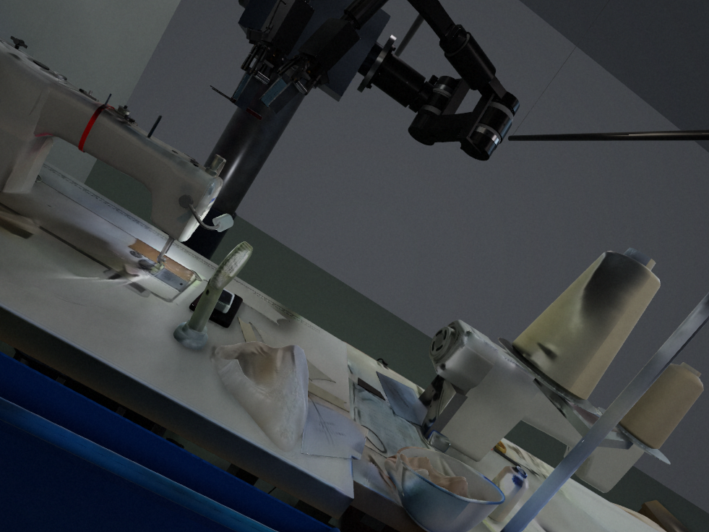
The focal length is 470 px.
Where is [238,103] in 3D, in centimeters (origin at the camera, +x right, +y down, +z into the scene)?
(-22.0, -30.9, 88.8)

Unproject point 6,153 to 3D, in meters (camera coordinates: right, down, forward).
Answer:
(-0.585, -0.189, 0.780)

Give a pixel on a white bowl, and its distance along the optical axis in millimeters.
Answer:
(460,512), 673 millimeters

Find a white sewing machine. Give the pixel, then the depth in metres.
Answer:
(29, 110), 0.767 metres

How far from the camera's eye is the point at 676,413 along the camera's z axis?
0.670 meters

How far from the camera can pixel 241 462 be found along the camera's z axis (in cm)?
61.6

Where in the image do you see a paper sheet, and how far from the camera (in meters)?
[321,418], 0.769 meters

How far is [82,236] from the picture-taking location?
2.725 ft

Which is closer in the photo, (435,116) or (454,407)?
(454,407)

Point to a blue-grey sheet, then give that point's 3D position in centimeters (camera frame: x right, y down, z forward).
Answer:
(401, 397), at (11.3, 31.5, 111.4)

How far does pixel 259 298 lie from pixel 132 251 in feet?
0.963

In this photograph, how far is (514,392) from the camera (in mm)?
995

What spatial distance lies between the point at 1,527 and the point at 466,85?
1.288 meters

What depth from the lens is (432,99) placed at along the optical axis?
1272 millimetres

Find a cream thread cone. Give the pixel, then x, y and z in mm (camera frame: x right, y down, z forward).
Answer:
[560, 338], at (301, 106, 681)

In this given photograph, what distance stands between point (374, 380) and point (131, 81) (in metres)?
2.020

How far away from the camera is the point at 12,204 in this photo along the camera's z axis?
2.556 ft

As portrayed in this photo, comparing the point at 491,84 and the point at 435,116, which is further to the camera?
the point at 435,116

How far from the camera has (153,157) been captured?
31.36 inches

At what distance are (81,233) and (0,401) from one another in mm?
460

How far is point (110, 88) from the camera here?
7.081ft

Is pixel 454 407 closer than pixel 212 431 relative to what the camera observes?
No
